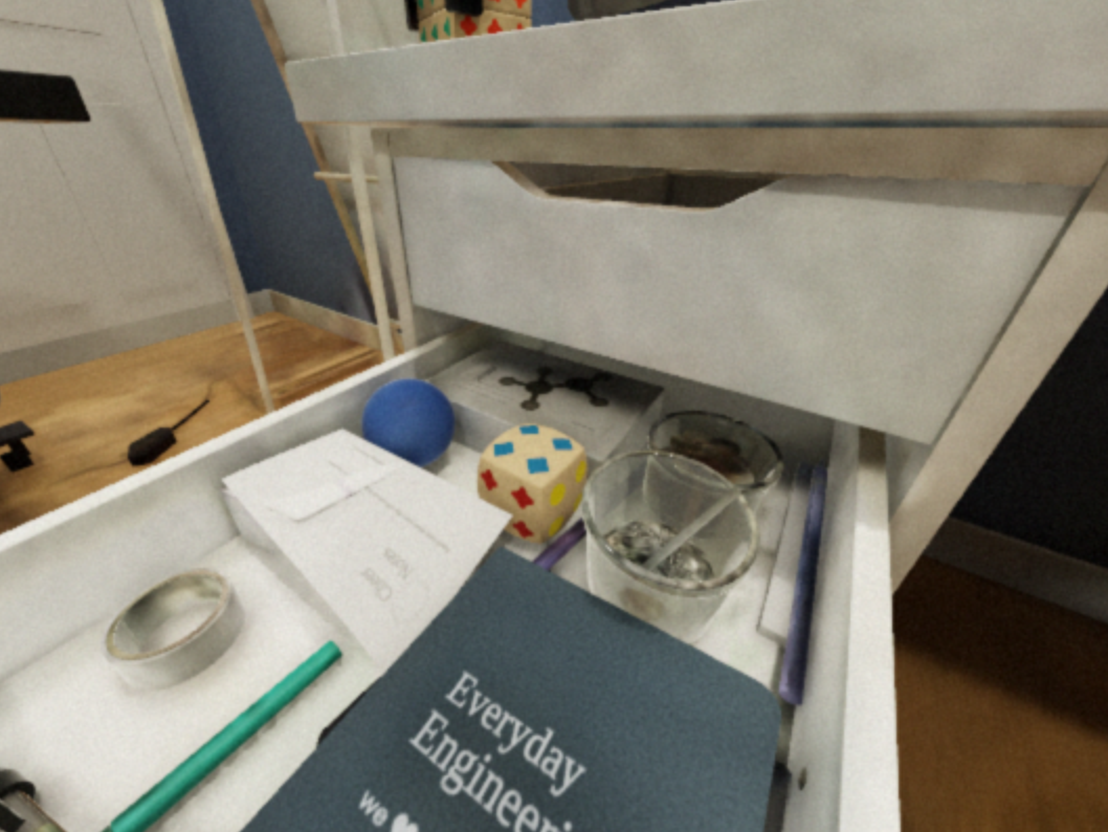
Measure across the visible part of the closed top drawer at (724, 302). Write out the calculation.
Physical size ≈ 31.7 cm
Endpoints: (412, 289), (1009, 314)
Size in pixels = sqrt((1009 - 412)^2 + (314 - 289)^2) = 598 px
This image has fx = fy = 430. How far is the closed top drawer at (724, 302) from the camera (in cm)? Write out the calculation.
Depth = focal length * physical size / size in pixels = 430 * 31.7 / 598 = 22.8 cm
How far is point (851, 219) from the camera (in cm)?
17.2
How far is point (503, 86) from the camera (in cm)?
21.2
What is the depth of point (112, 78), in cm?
142.3
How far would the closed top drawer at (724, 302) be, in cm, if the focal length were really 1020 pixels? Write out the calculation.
Depth = focal length * physical size / size in pixels = 1020 * 31.7 / 598 = 54.1 cm
